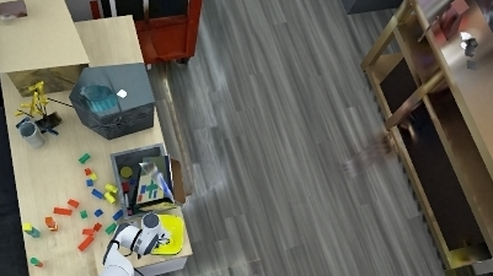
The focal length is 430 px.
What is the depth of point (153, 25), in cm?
303.4
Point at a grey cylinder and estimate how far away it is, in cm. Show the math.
Pixel: (33, 138)
Opposite edges: (23, 124), (41, 147)
Span in the image = sqrt((41 - 23)^2 + (147 - 124)^2) = 29 px
Physical span ≈ 15.5 cm
Depth = focal length * physical span / span in the image = 430 * 15.5 / 29 = 229.8 cm
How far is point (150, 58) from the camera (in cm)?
336.1
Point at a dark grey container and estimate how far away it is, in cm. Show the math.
Pixel: (126, 86)
Opposite edges: (75, 110), (151, 88)
Span in the image = sqrt((151 - 75)^2 + (110 - 88)^2) = 79 px
Physical span ≈ 41.3 cm
Depth = focal length * physical span / span in the image = 430 * 41.3 / 79 = 224.8 cm
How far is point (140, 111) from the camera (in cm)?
219.5
